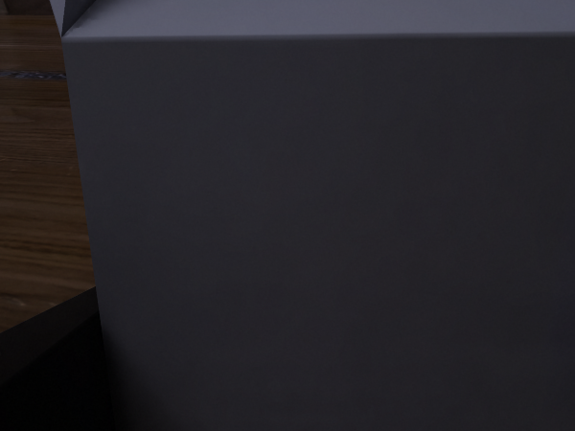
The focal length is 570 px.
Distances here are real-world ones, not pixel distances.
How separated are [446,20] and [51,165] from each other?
0.27 m

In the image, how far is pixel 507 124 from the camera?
2.86 inches

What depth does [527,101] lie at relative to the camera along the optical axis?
72 millimetres

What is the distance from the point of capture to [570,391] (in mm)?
88

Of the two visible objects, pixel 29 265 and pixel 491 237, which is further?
pixel 29 265

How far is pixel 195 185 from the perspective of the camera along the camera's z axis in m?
0.08

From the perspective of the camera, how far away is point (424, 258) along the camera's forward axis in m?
0.08

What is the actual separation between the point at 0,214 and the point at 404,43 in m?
0.23

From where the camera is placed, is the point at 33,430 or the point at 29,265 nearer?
the point at 33,430

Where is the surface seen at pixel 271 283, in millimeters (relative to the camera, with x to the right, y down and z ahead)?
(-2, 10, 81)

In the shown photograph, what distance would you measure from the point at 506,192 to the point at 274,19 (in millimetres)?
37

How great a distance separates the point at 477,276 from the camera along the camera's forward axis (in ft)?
0.26

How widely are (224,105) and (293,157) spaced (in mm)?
11

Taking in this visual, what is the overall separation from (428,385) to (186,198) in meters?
0.05

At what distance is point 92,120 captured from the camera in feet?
0.24

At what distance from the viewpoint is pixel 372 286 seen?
81mm

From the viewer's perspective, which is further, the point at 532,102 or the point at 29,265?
the point at 29,265

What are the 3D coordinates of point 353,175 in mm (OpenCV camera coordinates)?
(9, -5, 75)

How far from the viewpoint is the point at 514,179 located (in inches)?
2.97

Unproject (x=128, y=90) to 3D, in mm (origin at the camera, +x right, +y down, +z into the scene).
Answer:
(-20, -15, 71)
